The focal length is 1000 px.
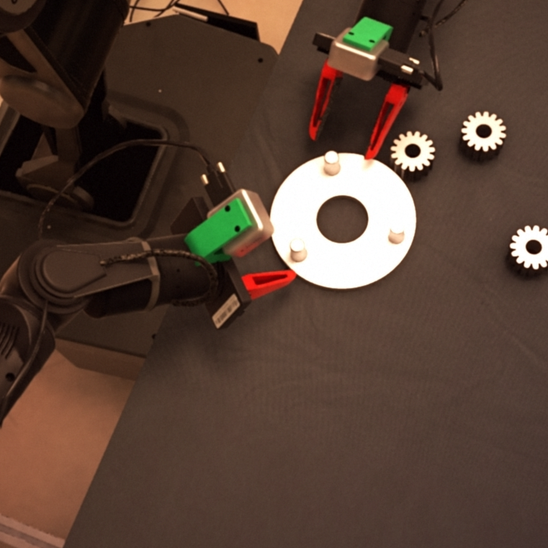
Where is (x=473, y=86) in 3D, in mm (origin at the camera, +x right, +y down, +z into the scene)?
(198, -187, 991)

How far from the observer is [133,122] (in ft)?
5.46

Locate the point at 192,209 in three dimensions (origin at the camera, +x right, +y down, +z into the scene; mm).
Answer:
(-71, -56, 863)

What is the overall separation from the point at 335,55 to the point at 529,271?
0.27m

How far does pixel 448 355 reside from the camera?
0.91 m

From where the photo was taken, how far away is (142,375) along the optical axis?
92.4cm

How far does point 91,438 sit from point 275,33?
91.2cm

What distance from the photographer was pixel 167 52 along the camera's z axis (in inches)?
66.98

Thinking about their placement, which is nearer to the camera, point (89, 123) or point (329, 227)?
point (329, 227)

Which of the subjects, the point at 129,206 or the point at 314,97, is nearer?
the point at 314,97

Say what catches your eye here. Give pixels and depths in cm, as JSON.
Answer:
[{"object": "silver carrier plate", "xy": [384, 255], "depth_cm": 93.3}]

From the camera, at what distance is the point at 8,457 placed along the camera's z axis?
185.0 cm

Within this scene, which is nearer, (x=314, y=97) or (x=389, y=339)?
(x=389, y=339)

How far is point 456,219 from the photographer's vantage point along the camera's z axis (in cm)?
94.7

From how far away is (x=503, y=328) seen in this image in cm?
91.0

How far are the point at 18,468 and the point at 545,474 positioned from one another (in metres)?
1.22

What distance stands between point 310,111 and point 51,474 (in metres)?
1.09

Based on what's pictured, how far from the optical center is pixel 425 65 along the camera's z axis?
100.3 cm
